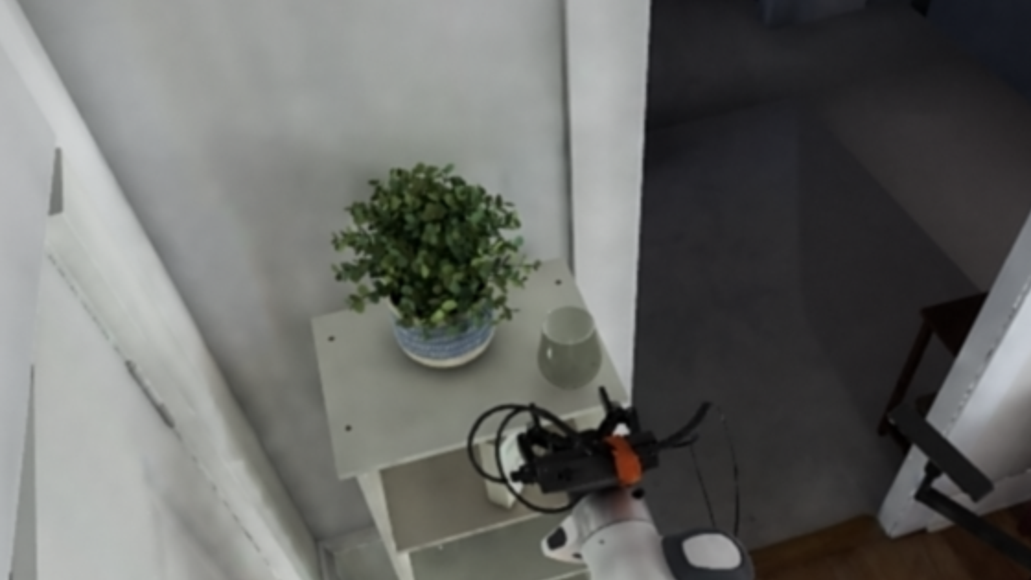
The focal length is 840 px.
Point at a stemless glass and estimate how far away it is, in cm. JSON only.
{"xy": [567, 356], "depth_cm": 109.1}
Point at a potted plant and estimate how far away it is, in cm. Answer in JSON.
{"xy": [457, 323], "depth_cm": 110.7}
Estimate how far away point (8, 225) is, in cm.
66.1
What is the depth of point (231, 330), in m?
1.298
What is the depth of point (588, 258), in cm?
140.1
